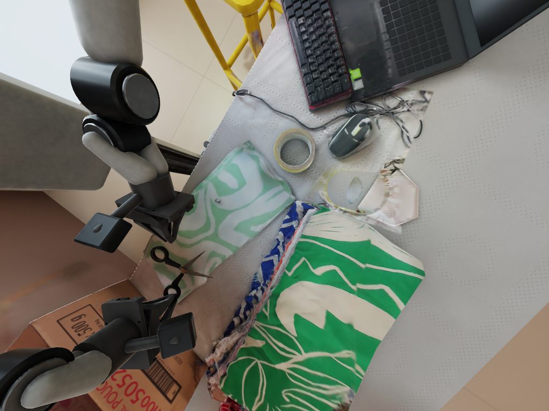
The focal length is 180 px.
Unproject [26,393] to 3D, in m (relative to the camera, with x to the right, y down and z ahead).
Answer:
(-0.209, 0.158, 0.150)

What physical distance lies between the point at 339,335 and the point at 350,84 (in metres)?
0.58

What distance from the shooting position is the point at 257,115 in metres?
0.49

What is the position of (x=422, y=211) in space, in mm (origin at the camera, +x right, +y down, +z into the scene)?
(364, 15, 439)

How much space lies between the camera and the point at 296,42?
434mm

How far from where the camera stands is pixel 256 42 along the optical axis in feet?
1.72

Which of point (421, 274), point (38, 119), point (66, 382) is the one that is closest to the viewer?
point (66, 382)

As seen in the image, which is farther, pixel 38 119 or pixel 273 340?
pixel 273 340

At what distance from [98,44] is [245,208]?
1.252ft

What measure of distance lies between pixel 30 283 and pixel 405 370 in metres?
1.81

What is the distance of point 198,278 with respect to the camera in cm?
54.7

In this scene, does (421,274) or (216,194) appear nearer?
(421,274)

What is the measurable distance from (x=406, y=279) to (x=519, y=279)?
0.29 m

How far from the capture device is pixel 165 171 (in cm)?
28.2

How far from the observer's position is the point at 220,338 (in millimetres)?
547

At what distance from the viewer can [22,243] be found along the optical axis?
1.17 metres

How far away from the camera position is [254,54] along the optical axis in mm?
571
